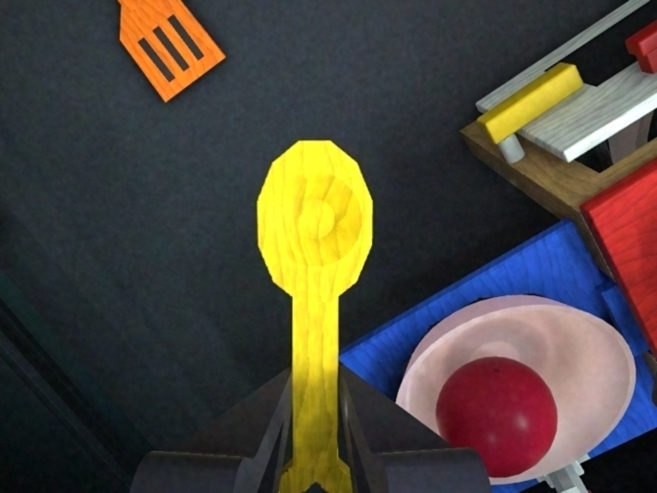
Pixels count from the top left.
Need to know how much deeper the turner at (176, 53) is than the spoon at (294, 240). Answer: 125 millimetres
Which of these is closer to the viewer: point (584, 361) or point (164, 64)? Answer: point (584, 361)
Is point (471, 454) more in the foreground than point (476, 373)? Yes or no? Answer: yes
